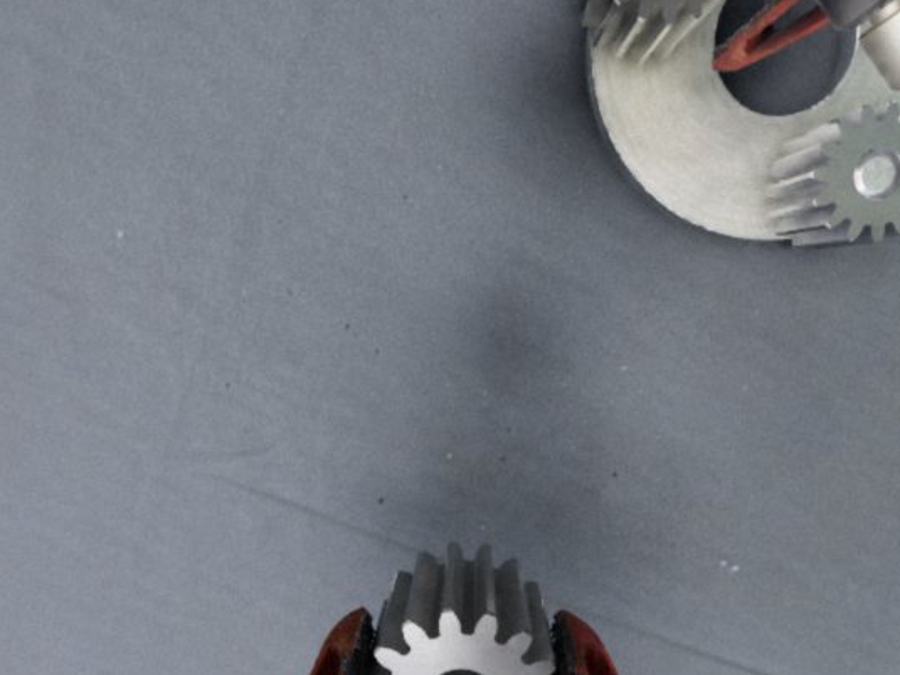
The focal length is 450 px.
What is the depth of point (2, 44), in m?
0.166
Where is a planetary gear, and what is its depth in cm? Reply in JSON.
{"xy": [826, 187], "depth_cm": 14.4}
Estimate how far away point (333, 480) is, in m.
0.192
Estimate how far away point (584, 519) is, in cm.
19.5
